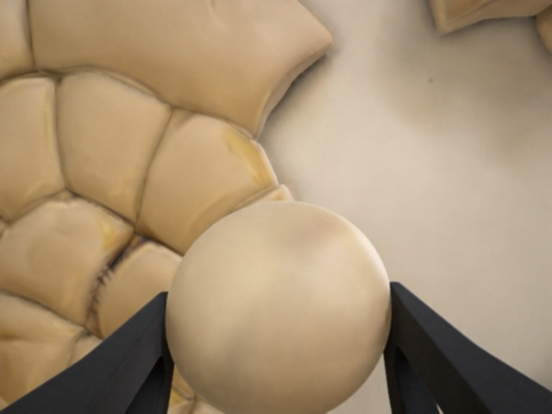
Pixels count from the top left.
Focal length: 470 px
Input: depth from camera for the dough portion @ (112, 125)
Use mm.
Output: The dough portion @ (112, 125) sits about 175 millimeters away.
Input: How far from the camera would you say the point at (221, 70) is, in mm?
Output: 178 millimeters, roughly.
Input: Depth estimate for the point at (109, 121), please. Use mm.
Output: The point at (109, 121) sits about 175 millimeters away.
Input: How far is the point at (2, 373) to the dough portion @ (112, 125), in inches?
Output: About 4.1 inches, straight-line.
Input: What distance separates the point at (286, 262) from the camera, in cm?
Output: Close to 9.1 centimeters.
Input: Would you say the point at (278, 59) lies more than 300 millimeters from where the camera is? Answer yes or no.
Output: no
